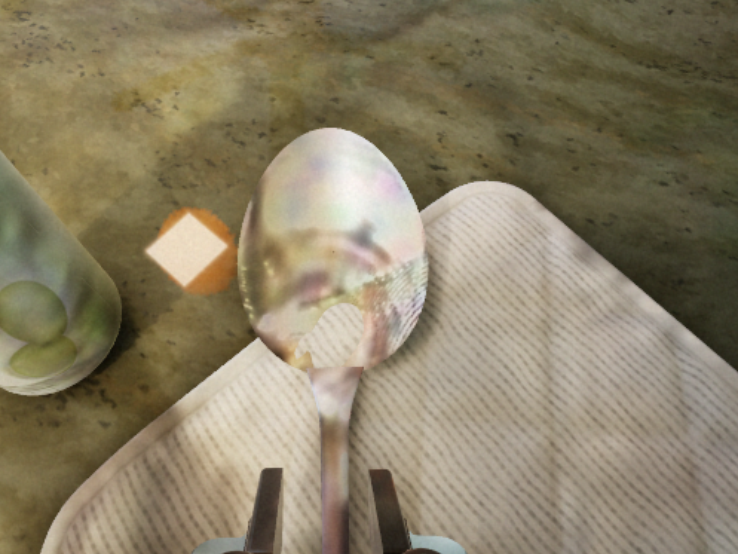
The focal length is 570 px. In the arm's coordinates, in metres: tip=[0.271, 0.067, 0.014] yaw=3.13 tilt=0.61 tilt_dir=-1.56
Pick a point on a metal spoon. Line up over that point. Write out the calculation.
Metal spoon: pixel (294, 219)
Where the gripper would land: (325, 503)
Error right in the picture ≈ -0.011 m
Error up in the picture ≈ 0.097 m
Picture right, in the arm's axes = (cos(yaw), sin(yaw)) = (cos(3.13), sin(3.13)) = (-1.000, 0.012)
Picture up, in the arm's axes = (-sin(yaw), cos(yaw)) = (-0.012, -1.000)
Move = error right × picture right + error up × picture up = -0.011 × (-1.000, 0.012) + 0.097 × (-0.012, -1.000) = (0.010, -0.097) m
Target = tip + move = (0.271, 0.067) + (0.010, -0.097) = (0.281, -0.030) m
Distance to move = √(0.010² + (-0.097)²) = 0.098 m
Lined up to begin with (within 0.02 m)? 0.098 ≥ 0.02, so no
